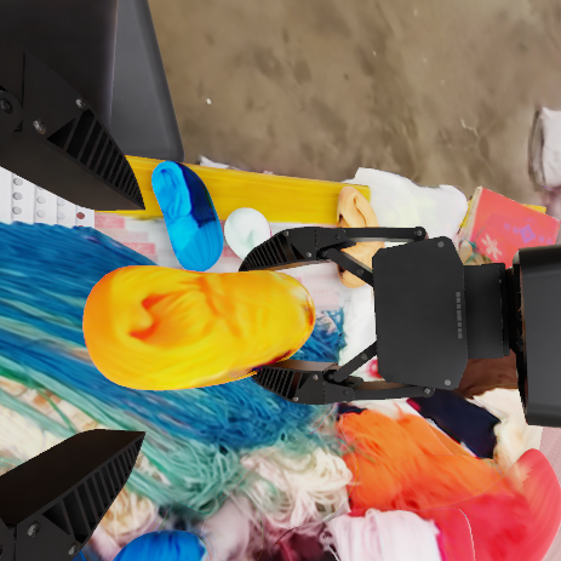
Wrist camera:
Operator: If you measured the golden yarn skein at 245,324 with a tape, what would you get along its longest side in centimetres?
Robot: About 15.0 cm, I think.
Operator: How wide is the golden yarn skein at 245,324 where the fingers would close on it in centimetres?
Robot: Somewhere near 7.4 cm.
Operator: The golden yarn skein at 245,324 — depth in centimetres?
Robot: It's 22.9 cm away.
